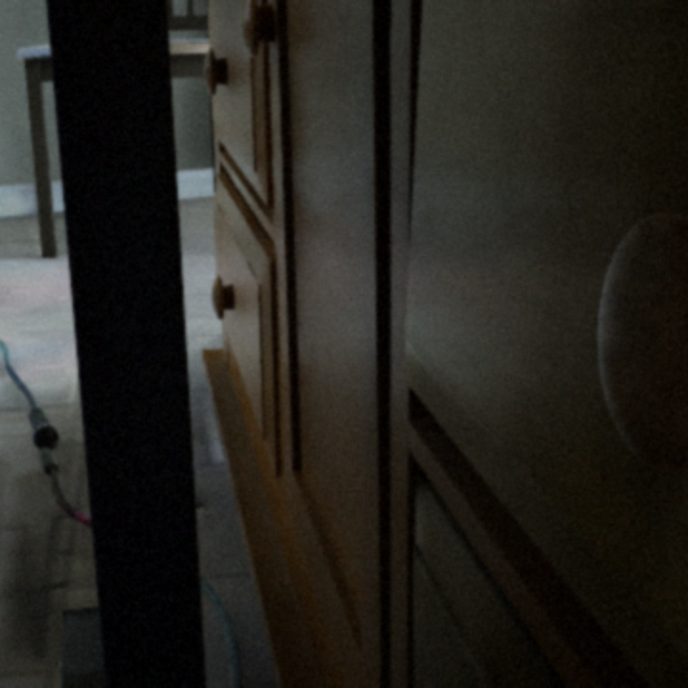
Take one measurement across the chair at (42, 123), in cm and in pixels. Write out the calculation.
Real size ≈ 39.9 cm
Edge pixels: (32, 46), (55, 223)
Size in pixels = sqrt((55 - 32)^2 + (223 - 46)^2) = 178 px
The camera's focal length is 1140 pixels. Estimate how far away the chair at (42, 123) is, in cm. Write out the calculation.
Depth = focal length * real size / size in pixels = 1140 * 39.9 / 178 = 255.5 cm
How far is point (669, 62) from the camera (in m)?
0.23
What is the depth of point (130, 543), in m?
0.42
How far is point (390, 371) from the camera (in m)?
0.53
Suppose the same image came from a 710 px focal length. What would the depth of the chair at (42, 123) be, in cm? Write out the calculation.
Depth = focal length * real size / size in pixels = 710 * 39.9 / 178 = 159.2 cm
